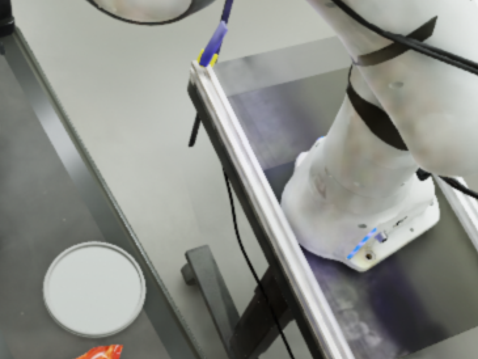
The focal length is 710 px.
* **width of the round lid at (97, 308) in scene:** 12.1cm
